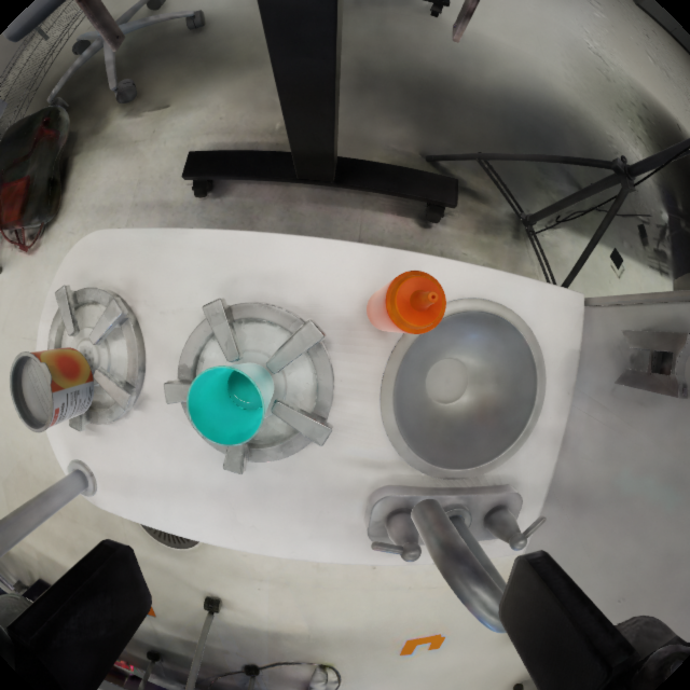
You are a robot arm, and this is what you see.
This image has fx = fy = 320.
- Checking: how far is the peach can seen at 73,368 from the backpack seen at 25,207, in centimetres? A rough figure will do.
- around 84 centimeters
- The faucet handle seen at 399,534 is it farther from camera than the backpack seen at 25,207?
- nope
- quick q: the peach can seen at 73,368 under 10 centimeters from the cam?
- nope
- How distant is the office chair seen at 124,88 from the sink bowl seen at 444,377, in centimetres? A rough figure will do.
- around 111 centimeters
